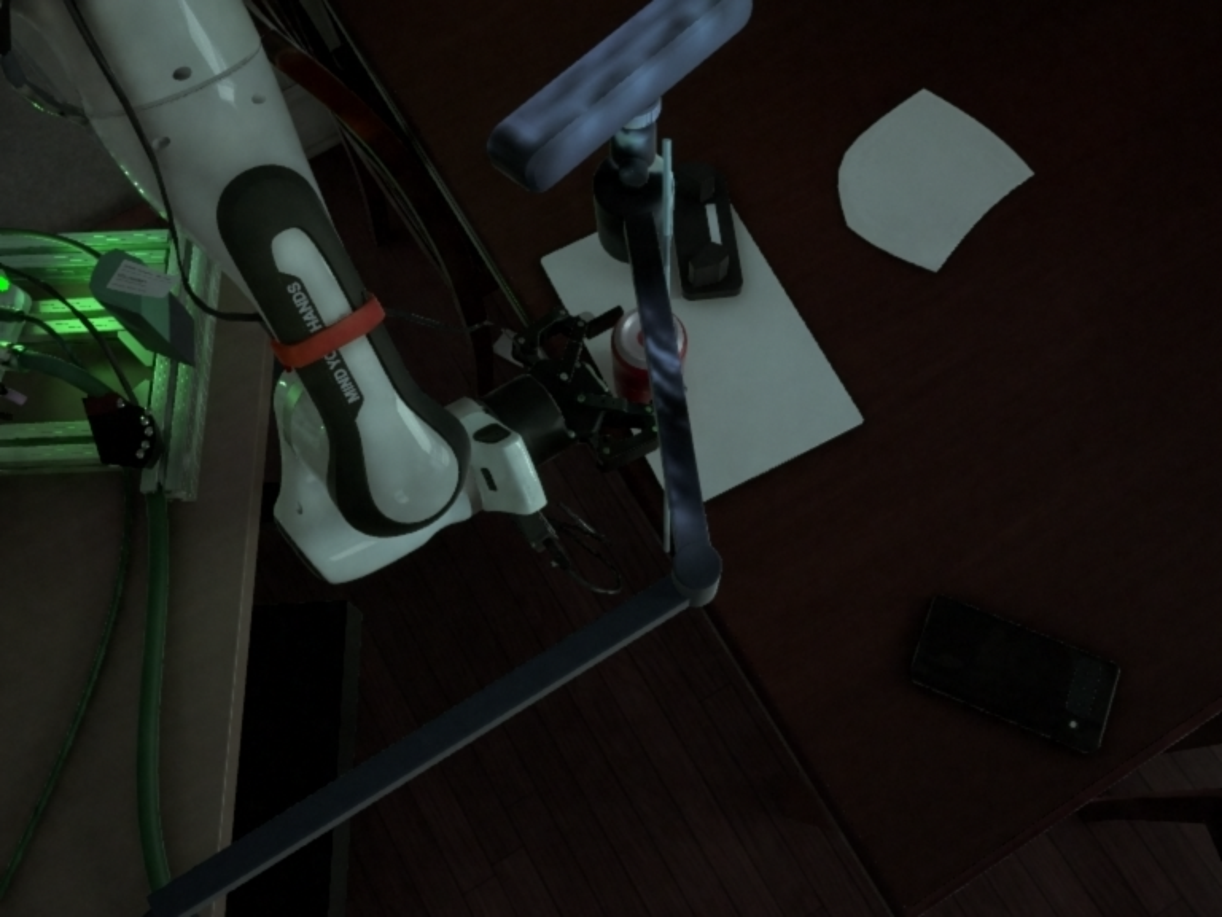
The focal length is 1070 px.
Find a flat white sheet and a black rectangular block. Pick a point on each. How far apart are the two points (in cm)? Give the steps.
Flat white sheet: pixel (933, 167), depth ≈ 109.5 cm
Black rectangular block: pixel (718, 247), depth ≈ 101.7 cm
Gap in the image plane ≈ 24.7 cm
Depth gap = 109.5 - 101.7 = 7.8 cm
Distance = √(gap in the image plane² + depth gap²) = √(24.7² + 7.8²) = 25.9 cm
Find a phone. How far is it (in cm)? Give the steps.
Location: (1068, 707)
Edge pixels: (921, 636), (1108, 711)
Apparent size = √((1108 - 921)² + (711 - 636)²) = 201 px
Physical size ≈ 16.5 cm
Distance = focal length × physical size / apparent size = 1070 × 16.5 / 201 = 87.8 cm
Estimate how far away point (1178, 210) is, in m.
1.072
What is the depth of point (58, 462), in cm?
98.2
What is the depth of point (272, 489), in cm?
170.1
